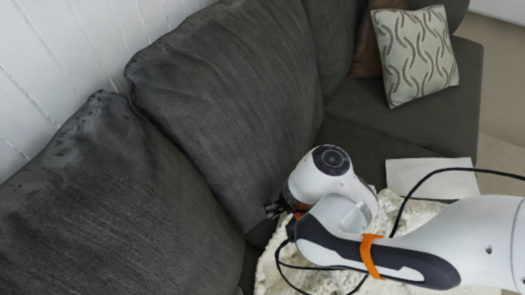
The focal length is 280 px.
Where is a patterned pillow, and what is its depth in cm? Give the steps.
Pixel: (400, 46)
Opposite edges: (408, 10), (424, 95)
Apparent size = √((424 - 408)² + (95 - 10)²) = 86 px
True size ≈ 33.7 cm
Depth = focal length · true size / apparent size = 280 · 33.7 / 86 = 109.7 cm
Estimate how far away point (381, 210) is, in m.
0.657
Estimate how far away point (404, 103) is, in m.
1.137
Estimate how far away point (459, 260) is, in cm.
32.4
